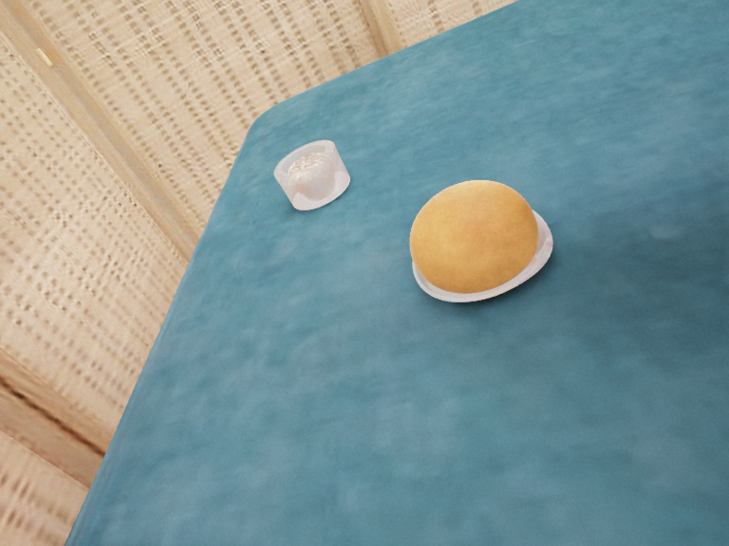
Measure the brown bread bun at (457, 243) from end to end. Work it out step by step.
True size: about 7.3 cm
Edge pixels: (415, 265), (531, 208)
Size in pixels = sqrt((531 - 415)^2 + (265 - 208)^2) = 129 px
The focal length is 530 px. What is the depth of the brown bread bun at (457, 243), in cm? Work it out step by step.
Depth = focal length * true size / size in pixels = 530 * 7.3 / 129 = 30.0 cm
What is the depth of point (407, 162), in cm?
47.0
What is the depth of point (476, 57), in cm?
58.3
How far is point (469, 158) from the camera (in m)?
0.43
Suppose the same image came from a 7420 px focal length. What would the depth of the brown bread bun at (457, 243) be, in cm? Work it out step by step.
Depth = focal length * true size / size in pixels = 7420 * 7.3 / 129 = 419.9 cm
